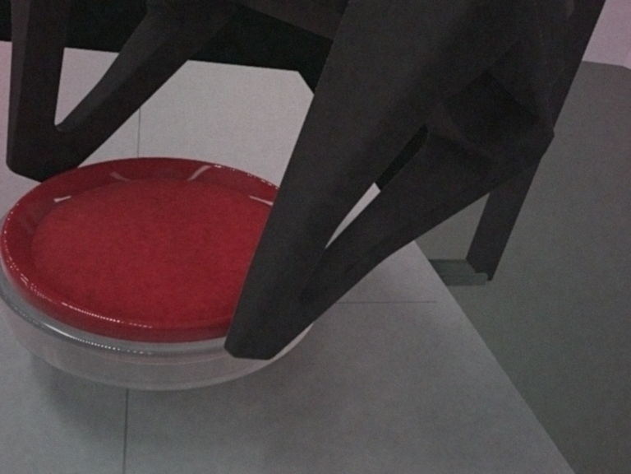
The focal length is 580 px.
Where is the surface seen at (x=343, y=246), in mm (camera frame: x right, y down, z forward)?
(6, 2, 119)

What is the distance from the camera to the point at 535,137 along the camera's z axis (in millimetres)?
118

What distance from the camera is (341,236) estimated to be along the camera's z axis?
120 mm

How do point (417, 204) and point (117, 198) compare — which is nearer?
point (417, 204)

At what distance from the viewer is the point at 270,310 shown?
0.105m

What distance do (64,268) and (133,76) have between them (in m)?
0.062

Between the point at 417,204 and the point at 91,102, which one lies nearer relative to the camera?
the point at 417,204

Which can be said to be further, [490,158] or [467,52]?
[490,158]

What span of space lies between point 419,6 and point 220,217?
0.089 meters

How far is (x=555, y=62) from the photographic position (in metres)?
0.105

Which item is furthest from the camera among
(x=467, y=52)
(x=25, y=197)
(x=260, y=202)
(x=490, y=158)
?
(x=260, y=202)

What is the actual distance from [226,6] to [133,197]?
67 millimetres

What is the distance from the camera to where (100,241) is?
137 millimetres

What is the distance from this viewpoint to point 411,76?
0.081 m

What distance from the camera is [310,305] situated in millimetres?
115

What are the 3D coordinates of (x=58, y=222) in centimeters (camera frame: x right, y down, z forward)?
(-6.3, -0.4, 14.1)

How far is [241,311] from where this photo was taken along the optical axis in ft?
0.344

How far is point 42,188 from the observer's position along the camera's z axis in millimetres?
146

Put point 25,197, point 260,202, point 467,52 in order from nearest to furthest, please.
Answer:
point 467,52, point 25,197, point 260,202

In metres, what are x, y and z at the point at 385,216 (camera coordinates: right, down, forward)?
(0.015, -0.004, 0.120)

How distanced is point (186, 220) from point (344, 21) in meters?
0.080

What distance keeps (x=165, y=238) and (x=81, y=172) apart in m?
0.035
